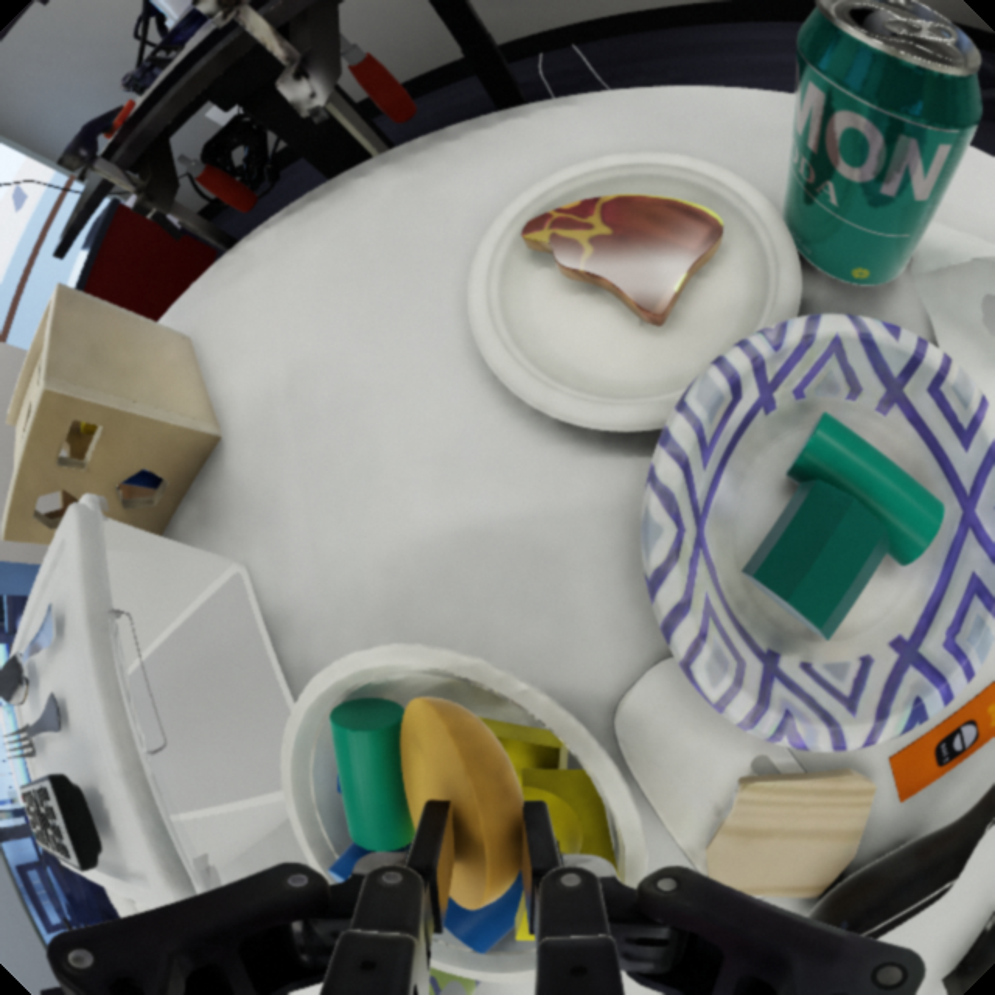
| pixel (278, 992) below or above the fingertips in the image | Below. |
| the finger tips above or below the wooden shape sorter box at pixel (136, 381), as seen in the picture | Below. |
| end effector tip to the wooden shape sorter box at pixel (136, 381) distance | 32.6 centimetres. |
